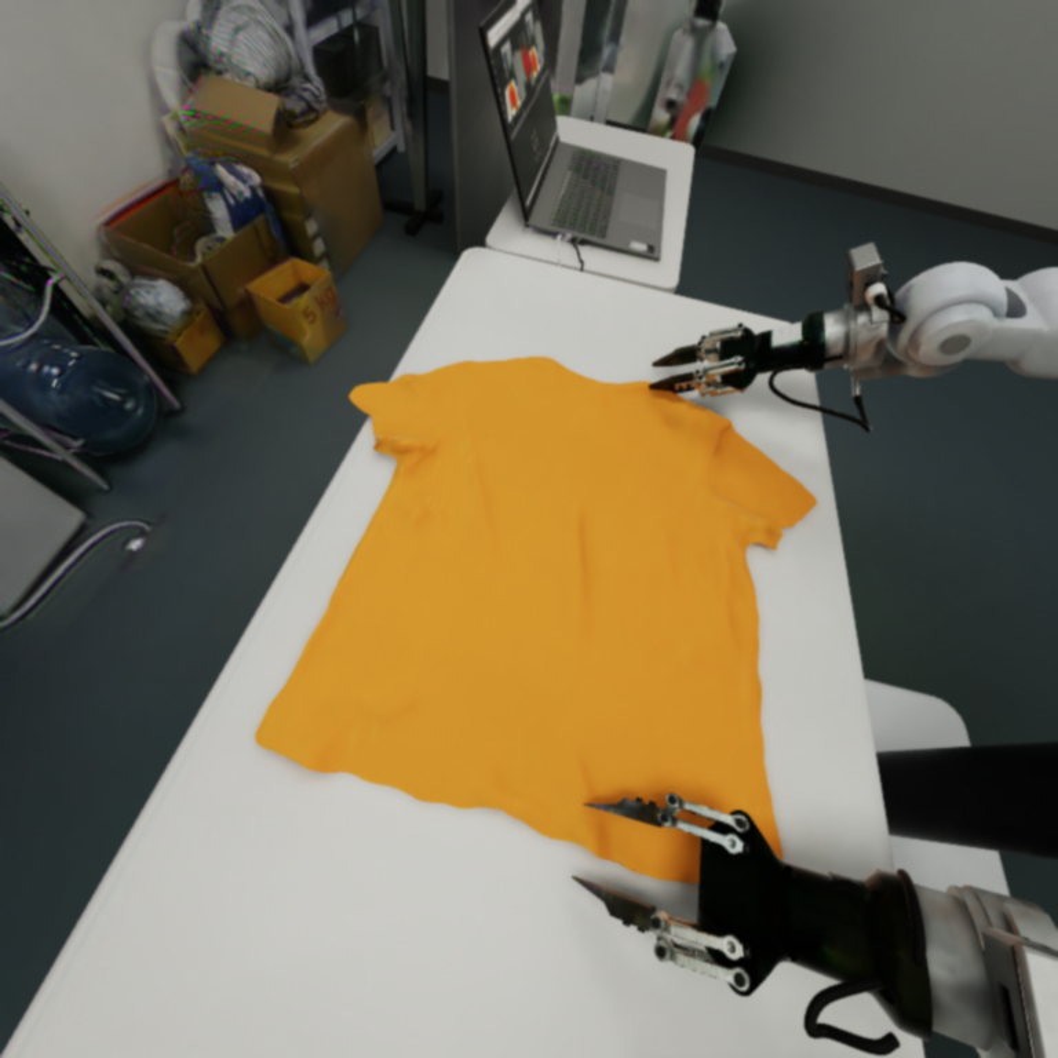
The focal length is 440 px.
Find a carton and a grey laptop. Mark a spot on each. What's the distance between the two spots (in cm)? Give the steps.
Carton: at (223, 104), depth ~ 140.3 cm
Grey laptop: at (576, 182), depth ~ 87.9 cm
Difference in the image plane ~ 126.5 cm
Depth difference = 140.3 - 87.9 = 52.4 cm
Straight-line distance = sqrt(difference in the image plane**2 + depth difference**2) = sqrt(126.5**2 + 52.4**2) = 136.9 cm
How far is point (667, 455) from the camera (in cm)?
56.3
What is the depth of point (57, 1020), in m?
0.277
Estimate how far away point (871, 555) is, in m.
1.464
